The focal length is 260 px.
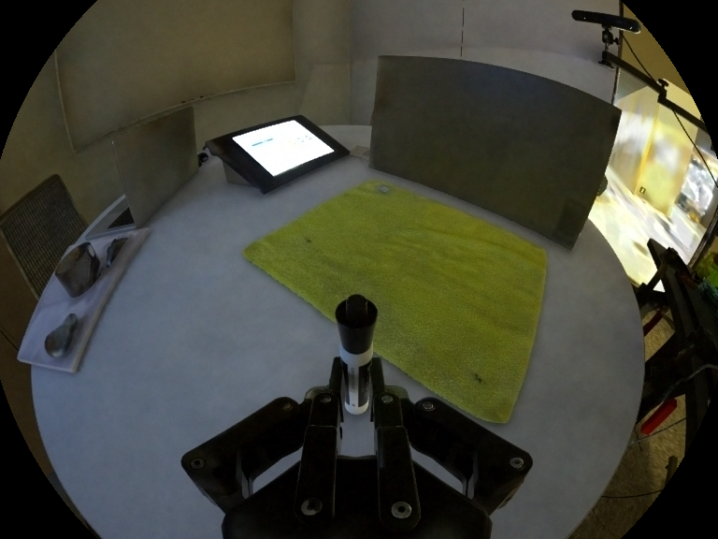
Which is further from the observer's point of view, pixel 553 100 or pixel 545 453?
pixel 553 100

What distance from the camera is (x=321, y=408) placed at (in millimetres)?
101

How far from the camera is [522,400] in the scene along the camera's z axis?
0.582 feet

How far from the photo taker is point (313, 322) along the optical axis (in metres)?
0.247

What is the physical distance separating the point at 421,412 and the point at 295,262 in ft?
0.807

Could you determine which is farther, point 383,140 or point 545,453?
point 383,140

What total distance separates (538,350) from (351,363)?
0.215 metres

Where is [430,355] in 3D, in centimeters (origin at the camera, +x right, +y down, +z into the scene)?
(6.4, 7.6, 21.6)

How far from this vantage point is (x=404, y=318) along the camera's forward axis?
0.247 meters

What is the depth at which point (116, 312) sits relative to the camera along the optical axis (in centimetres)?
23.4

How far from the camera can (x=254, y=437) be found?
81mm

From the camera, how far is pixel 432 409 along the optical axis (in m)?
0.098

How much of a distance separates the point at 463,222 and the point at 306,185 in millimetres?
309

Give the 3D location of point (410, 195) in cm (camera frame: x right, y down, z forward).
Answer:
(9.6, -13.8, 46.1)

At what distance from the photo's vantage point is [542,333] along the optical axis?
0.230 metres

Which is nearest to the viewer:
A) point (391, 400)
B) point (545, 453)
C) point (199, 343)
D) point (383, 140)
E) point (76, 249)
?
point (391, 400)

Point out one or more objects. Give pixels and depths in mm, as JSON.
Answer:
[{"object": "yellow-green cloth", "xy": [450, 306], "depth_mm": 259}, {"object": "black tablet", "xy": [263, 168], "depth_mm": 480}, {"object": "laptop", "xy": [155, 144], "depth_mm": 388}]

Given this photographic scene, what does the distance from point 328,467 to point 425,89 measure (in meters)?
0.526
